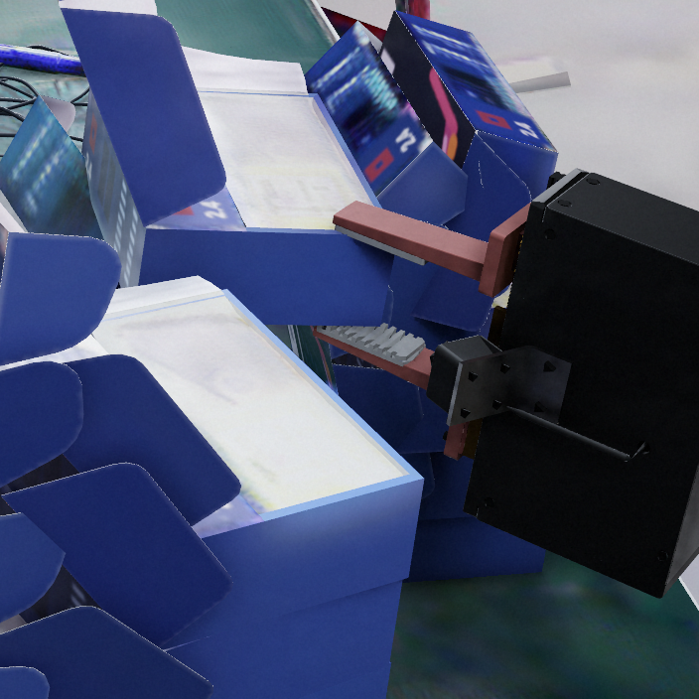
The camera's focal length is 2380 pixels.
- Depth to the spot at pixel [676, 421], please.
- 0.884m
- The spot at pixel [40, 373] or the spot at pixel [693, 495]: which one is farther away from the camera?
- the spot at pixel [693, 495]
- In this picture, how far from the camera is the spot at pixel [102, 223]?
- 0.995m
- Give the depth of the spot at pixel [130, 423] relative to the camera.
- 0.696m
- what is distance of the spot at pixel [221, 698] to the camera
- 0.798m
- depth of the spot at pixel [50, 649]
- 0.726m
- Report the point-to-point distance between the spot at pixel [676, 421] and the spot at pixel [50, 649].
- 0.272m
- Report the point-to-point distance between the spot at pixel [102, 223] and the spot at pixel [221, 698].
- 0.266m
